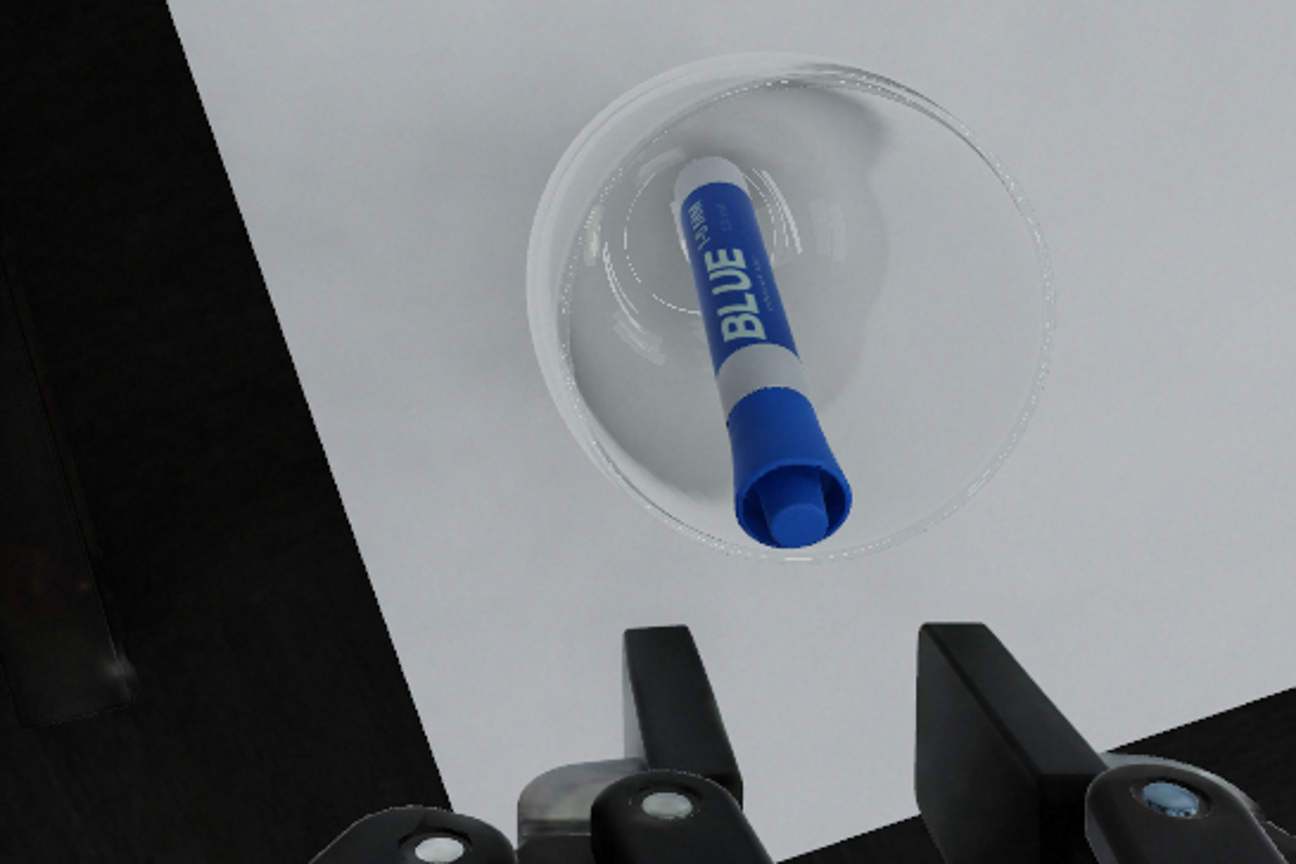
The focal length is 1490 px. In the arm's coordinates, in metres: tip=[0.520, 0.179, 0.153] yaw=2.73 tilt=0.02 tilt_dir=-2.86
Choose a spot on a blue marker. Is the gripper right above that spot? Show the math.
Blue marker: pixel (732, 290)
Spot straight below the gripper: (628, 368)
Error right in the image ≈ 0.015 m
Error up in the image ≈ 0.025 m
Image right, in the arm's axes = (cos(yaw), sin(yaw)) = (cos(2.73), sin(2.73)) = (-0.916, 0.400)
Image up, in the arm's axes = (-sin(yaw), cos(yaw)) = (-0.400, -0.916)
Move = error right · image right + error up · image up = 0.015 · (-0.916, 0.400) + 0.025 · (-0.400, -0.916) = (-0.024, -0.017) m
Target = tip + move = (0.520, 0.179) + (-0.024, -0.017) = (0.496, 0.162) m
Distance to move = √((-0.024)² + (-0.017)²) = 0.029 m
Lined up (within 0.02 m)? 0.029 ≥ 0.02, so no
